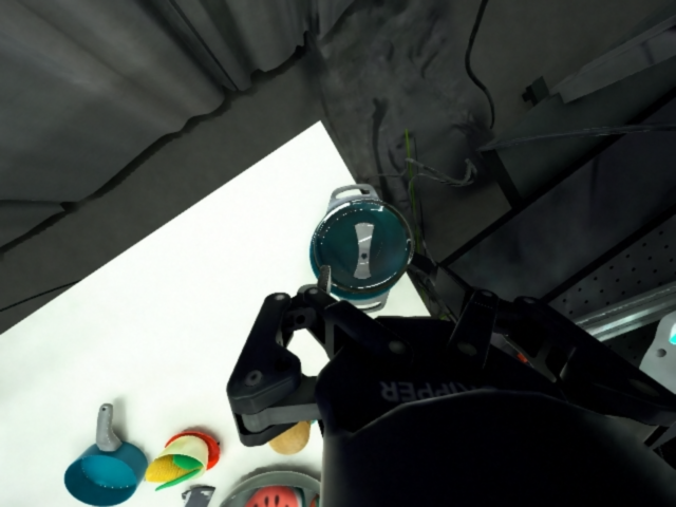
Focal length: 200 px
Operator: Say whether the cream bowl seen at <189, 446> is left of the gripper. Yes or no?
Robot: yes
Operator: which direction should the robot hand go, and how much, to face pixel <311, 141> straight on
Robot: left by 77 millimeters, then up by 122 millimeters
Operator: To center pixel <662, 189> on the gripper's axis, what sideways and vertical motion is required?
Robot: right by 407 millimeters, then up by 60 millimeters
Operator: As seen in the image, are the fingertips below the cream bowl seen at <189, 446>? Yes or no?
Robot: no
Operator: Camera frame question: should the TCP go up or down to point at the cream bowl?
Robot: down
